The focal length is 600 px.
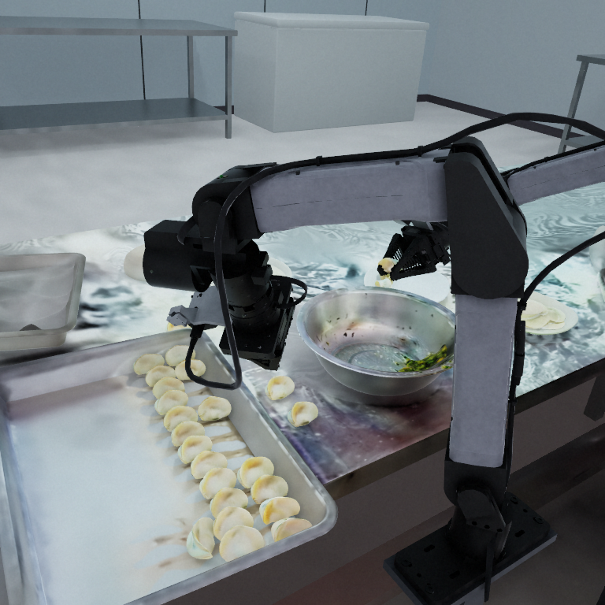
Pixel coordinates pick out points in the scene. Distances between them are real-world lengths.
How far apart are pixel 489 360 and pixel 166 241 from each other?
345mm

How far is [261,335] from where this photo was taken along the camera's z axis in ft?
2.250

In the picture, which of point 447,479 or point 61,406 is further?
point 61,406

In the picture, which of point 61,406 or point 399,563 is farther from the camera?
point 61,406

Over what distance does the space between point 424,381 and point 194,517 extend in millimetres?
409

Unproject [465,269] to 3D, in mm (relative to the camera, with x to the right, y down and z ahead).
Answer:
(139, -29, 518)

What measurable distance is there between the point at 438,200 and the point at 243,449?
49.5 centimetres

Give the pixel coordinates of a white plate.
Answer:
(568, 312)

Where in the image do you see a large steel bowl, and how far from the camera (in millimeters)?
(376, 342), 1131 millimeters

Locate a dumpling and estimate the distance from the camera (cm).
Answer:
[222,409], 91.2 cm

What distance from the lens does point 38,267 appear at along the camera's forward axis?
127.2 centimetres

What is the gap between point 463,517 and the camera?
67.1 centimetres

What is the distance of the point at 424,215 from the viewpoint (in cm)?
52.5

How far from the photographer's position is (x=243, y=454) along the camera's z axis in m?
0.849

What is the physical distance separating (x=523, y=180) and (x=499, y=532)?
1.902 ft

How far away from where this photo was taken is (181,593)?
2.001 ft

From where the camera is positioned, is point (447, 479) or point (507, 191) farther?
point (447, 479)

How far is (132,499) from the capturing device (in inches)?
30.14

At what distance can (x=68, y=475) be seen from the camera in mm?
794

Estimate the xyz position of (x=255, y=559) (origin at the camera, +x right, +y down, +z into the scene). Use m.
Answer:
(-0.050, 0.276, 0.649)
